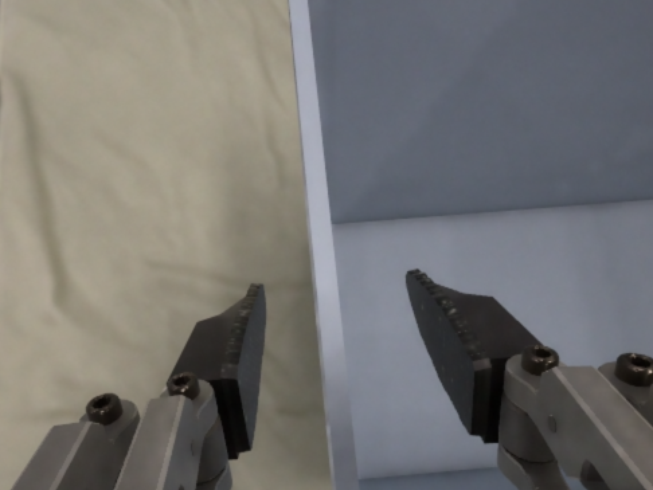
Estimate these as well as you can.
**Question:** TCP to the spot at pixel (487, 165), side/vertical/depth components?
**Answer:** Move 150 mm right, 13 mm up and 248 mm forward.

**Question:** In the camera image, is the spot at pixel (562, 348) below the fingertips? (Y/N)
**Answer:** Y.

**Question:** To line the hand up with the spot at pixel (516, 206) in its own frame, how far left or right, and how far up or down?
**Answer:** Aligning the claw with the spot at pixel (516, 206) in the gripper's frame takes 223 mm right and 39 mm down.

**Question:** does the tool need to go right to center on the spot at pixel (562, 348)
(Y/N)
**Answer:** Y

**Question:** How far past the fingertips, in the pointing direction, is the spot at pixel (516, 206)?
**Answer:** Roughly 328 mm.

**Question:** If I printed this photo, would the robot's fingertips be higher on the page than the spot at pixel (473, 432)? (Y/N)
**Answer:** Y.

